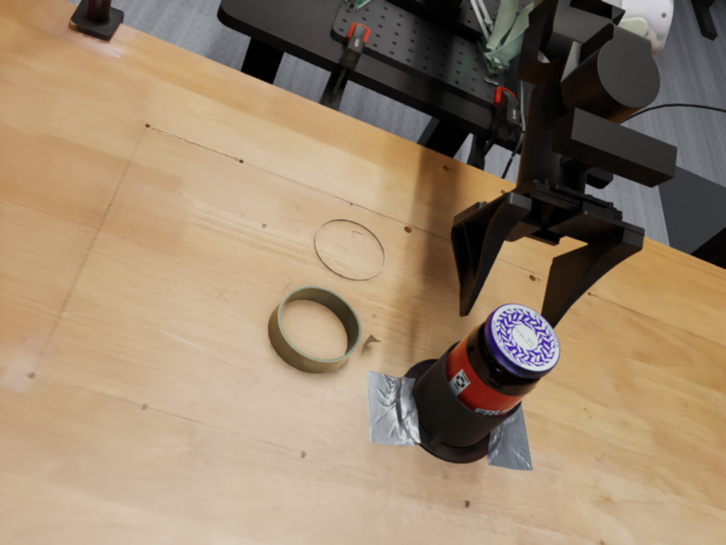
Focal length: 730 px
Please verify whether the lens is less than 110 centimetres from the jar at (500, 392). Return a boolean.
true
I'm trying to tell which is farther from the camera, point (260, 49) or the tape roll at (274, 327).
point (260, 49)
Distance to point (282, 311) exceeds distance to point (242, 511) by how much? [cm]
12.3 centimetres
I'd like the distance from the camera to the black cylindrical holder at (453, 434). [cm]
64.4 centimetres
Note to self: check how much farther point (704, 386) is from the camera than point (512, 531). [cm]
20.7 centimetres
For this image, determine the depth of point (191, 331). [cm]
63.4 centimetres
